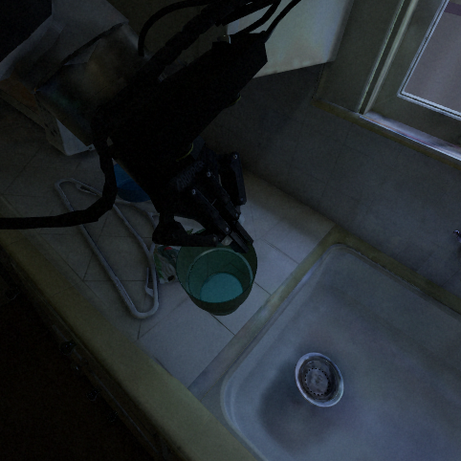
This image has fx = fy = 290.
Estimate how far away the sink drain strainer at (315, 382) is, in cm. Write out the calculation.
Physical span ≈ 7.6 cm
Edges: (307, 391), (330, 368)
Span in pixels = √((330 − 307)² + (391 − 368)²) = 33 px
Distance = focal length × physical span ÷ span in pixels = 290 × 7.6 ÷ 33 = 66.8 cm
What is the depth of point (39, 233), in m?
0.556
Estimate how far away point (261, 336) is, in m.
0.516
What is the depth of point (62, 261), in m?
0.522
